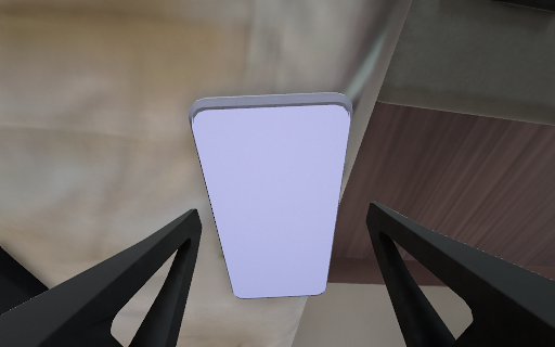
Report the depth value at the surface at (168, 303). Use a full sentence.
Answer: The depth of the surface at (168, 303) is 0.090 m.
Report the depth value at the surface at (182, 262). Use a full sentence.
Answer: The depth of the surface at (182, 262) is 0.099 m.
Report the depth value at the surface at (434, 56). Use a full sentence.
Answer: The depth of the surface at (434, 56) is 0.290 m.
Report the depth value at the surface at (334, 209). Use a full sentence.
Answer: The depth of the surface at (334, 209) is 0.123 m.
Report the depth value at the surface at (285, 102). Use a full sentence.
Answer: The depth of the surface at (285, 102) is 0.091 m.
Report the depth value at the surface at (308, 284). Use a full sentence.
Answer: The depth of the surface at (308, 284) is 0.161 m.
